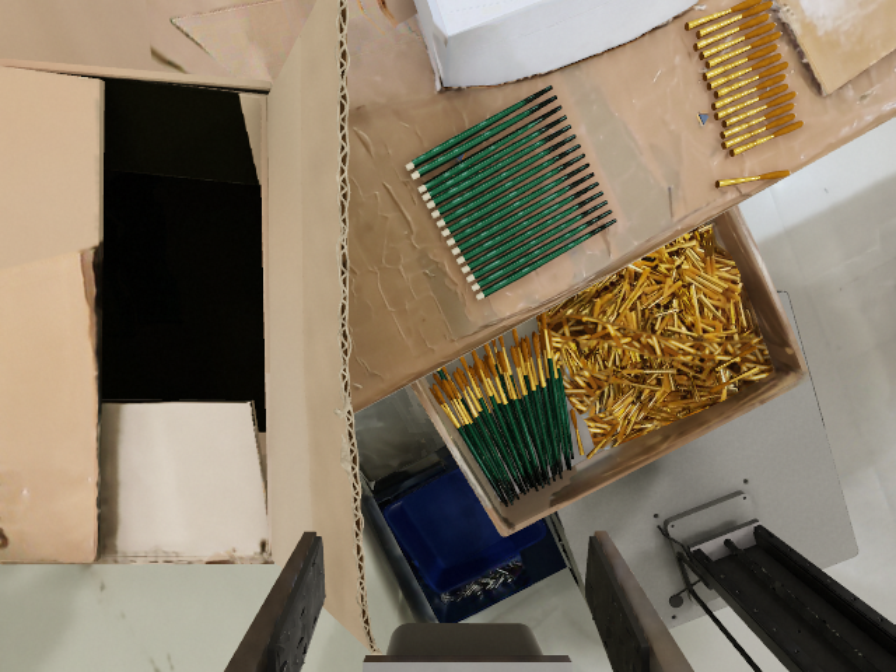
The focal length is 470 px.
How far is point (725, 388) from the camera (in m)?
0.600
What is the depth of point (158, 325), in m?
0.393
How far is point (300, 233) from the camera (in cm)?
20.2
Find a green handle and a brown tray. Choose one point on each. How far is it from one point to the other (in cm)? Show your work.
Green handle: pixel (479, 128), depth: about 38.3 cm
Brown tray: pixel (777, 332), depth: about 57.3 cm
Offset in the image plane: about 40.7 cm
Depth offset = 57.3 - 38.3 = 19.0 cm
Distance = sqrt(offset in the image plane^2 + depth offset^2) = sqrt(40.7^2 + 19.0^2) = 44.9 cm
